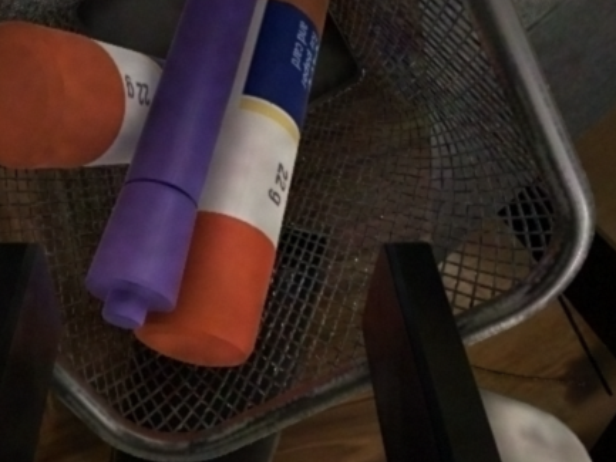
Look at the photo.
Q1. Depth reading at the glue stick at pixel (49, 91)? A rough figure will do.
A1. 11 cm.

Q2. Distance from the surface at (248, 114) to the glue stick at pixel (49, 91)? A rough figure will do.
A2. 5 cm.

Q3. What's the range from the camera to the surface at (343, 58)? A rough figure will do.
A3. 20 cm.

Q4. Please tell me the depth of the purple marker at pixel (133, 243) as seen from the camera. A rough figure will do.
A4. 12 cm.

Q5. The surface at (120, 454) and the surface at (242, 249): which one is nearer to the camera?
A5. The surface at (242, 249).

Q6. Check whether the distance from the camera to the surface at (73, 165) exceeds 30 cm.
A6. No.

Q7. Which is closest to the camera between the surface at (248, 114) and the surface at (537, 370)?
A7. The surface at (248, 114).

